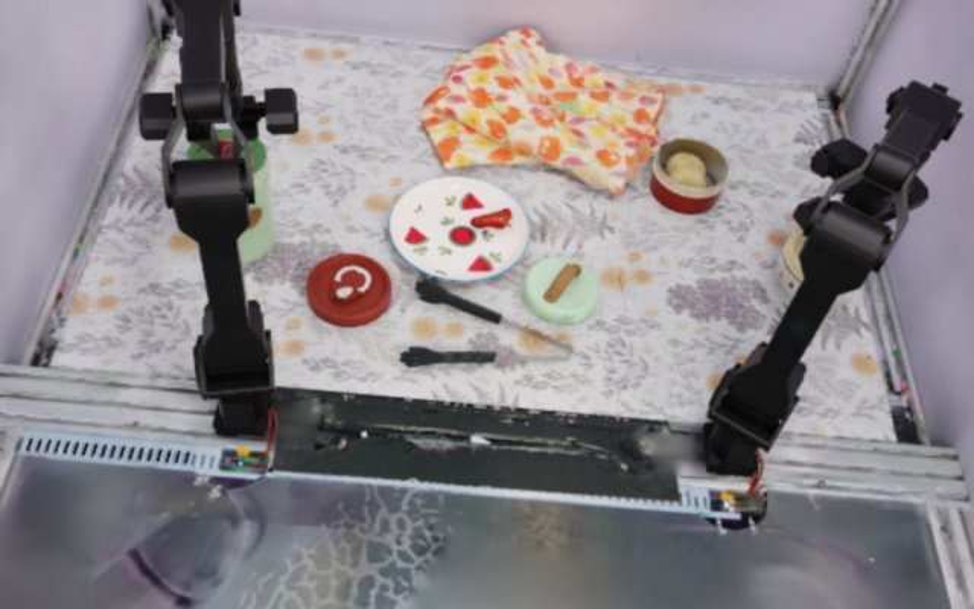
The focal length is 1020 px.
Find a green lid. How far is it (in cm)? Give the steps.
Pixel: (569, 294)
Edge pixels: (520, 291), (599, 291)
Apparent size = 599 − 520 = 79 px
Real size ≈ 11.0 cm
Depth = focal length × real size / apparent size = 1020 × 11.0 / 79 = 142.0 cm
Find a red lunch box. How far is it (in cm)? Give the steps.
Pixel: (661, 191)
Edge pixels: (653, 159), (721, 193)
Apparent size = √((721 − 653)² + (193 − 159)²) = 76 px
Real size ≈ 11.7 cm
Depth = focal length × real size / apparent size = 1020 × 11.7 / 76 = 157.0 cm
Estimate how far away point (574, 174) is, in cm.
157.6
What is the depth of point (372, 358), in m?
1.355
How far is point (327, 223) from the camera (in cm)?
149.4
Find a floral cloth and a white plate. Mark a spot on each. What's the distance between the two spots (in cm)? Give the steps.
Floral cloth: pixel (513, 122), depth ≈ 159.9 cm
White plate: pixel (445, 229), depth ≈ 149.7 cm
Gap across the image ≈ 20.2 cm
Depth gap = 159.9 − 149.7 = 10.2 cm
Total distance = √(gap across the image² + depth gap²) = √(20.2² + 10.2²) = 22.6 cm
